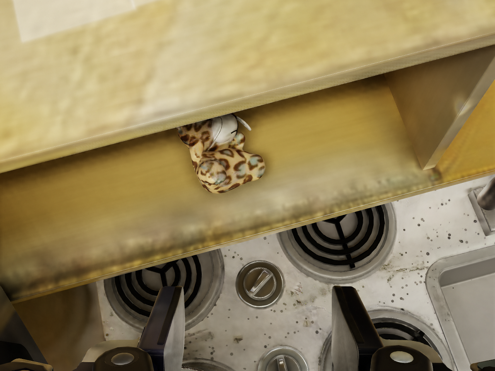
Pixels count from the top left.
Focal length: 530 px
distance left right from fingers to the stuffed toy animal seen at [223, 166] (mm)? Reply in plain English.
Answer: Best guess: 18 millimeters to the left.
How far ahead of the fingertips is the stove knob seen at [254, 285], measured along the gripper's pointing direction (mm)? Reply in plain English.
Answer: Looks like 387 millimeters.
For alignment with point [323, 263], would you move the gripper left or right? Reply in plain English.
Answer: Hmm, right.
